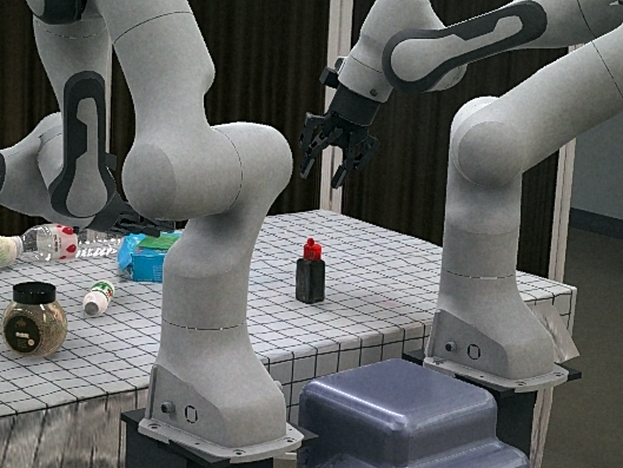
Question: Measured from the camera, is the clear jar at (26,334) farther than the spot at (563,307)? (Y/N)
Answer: N

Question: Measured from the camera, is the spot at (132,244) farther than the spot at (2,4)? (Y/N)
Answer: N

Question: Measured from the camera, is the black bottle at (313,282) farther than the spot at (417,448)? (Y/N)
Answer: Y

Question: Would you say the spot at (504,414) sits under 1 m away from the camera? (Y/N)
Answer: N

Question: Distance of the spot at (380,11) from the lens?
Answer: approx. 2.51 m

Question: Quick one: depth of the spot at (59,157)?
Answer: approx. 2.34 m

